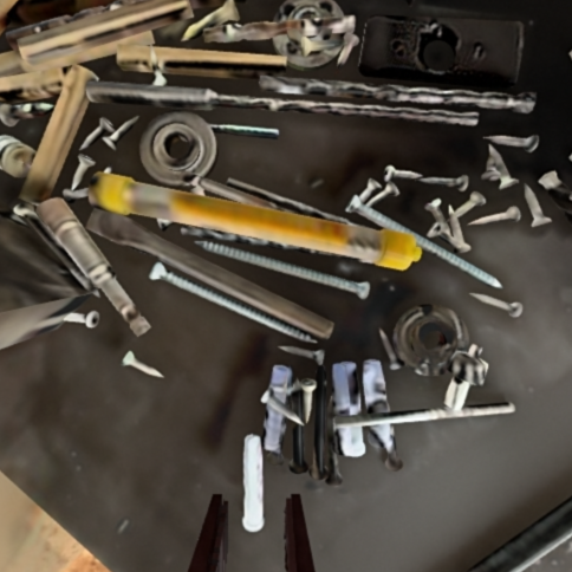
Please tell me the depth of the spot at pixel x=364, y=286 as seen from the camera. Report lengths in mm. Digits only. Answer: 131
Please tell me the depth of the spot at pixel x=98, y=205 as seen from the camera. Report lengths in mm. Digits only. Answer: 111
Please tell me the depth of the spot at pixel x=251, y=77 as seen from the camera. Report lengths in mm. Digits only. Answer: 122
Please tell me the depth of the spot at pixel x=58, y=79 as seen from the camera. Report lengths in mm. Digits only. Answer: 115
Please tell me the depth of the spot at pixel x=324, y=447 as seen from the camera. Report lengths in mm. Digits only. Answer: 142
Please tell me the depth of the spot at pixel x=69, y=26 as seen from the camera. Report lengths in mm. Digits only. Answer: 108
